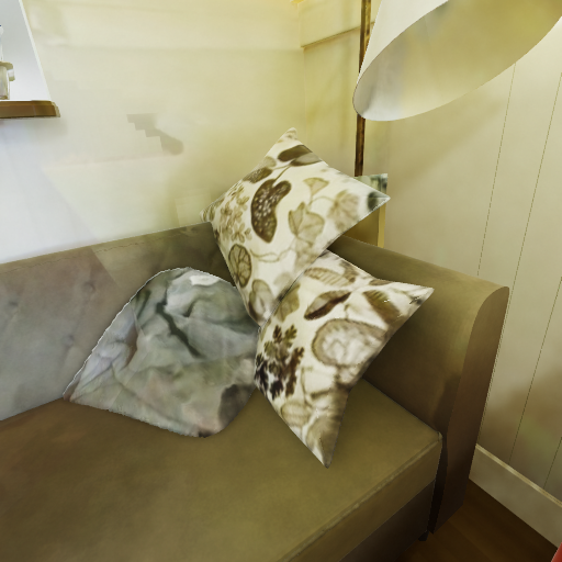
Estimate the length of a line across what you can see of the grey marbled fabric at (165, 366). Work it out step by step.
Physical size ≈ 38.3 cm
Edges: (149, 423), (194, 270)
Size in pixels = √((194 − 149)² + (423 − 270)²) = 159 px
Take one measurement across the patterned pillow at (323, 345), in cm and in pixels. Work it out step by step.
Physical size ≈ 32.9 cm
Edges: (281, 418), (367, 273)
Size in pixels = √((367 − 281)² + (418 − 273)²) = 169 px
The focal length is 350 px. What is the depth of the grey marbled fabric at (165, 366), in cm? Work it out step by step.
Distance = focal length × physical size / size in pixels = 350 × 38.3 / 159 = 84.3 cm
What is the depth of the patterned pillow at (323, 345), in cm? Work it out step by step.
Distance = focal length × physical size / size in pixels = 350 × 32.9 / 169 = 68.1 cm
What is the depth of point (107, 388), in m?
0.786
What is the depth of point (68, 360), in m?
0.840
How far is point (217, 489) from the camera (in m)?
0.575
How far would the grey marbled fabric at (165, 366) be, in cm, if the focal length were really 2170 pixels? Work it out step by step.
Distance = focal length × physical size / size in pixels = 2170 × 38.3 / 159 = 522.7 cm
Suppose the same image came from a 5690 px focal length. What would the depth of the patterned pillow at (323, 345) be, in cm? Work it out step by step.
Distance = focal length × physical size / size in pixels = 5690 × 32.9 / 169 = 1107.7 cm
